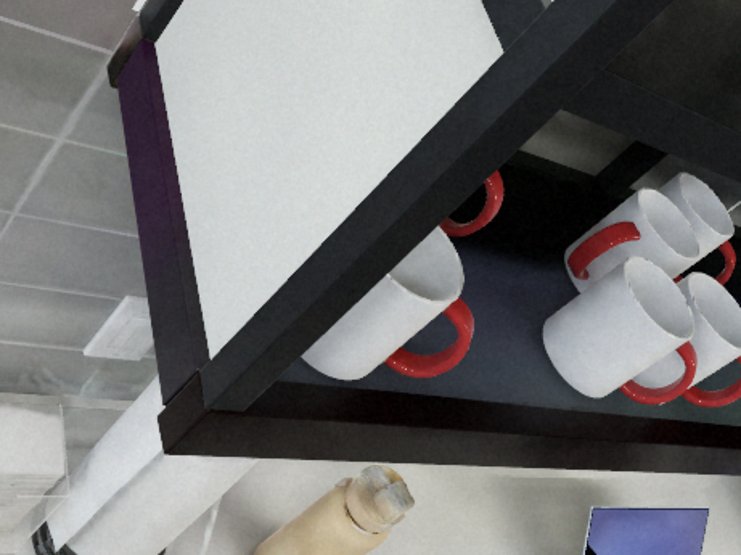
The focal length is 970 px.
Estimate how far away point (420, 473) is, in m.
1.599
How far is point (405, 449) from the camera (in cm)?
68.0
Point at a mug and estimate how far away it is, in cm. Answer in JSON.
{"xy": [606, 343], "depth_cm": 77.8}
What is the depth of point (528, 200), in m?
0.951
